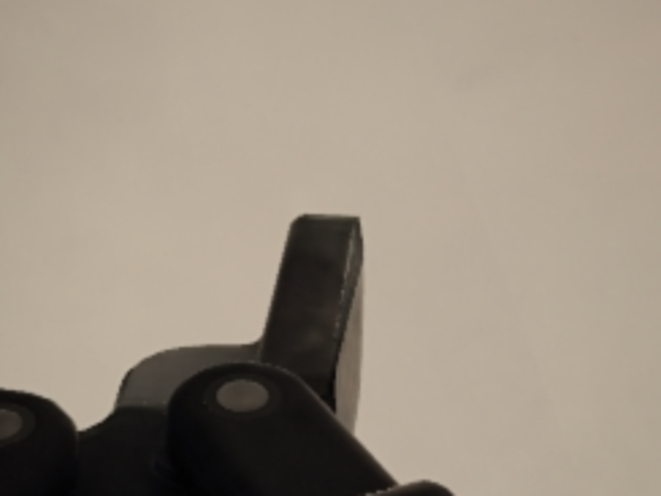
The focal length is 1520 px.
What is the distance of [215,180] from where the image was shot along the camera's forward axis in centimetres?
41.9

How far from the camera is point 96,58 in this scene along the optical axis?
0.410 metres

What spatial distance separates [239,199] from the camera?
0.421 metres

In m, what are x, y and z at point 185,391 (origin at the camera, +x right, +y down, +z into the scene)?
(-0.011, 0.011, 0.120)

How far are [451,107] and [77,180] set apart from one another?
11.0cm

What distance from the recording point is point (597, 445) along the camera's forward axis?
433mm

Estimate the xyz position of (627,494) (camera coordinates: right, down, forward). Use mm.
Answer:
(87, 73, 439)

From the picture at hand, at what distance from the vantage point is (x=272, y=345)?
13.3 centimetres

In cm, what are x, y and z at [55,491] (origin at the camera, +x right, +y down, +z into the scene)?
(-2.0, 1.8, 11.2)

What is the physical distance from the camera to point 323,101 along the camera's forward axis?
0.400 metres

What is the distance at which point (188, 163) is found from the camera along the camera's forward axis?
0.419 m

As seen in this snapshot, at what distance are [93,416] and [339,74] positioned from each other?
14.5cm

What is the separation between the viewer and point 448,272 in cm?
41.6

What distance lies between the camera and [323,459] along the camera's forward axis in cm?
11.1
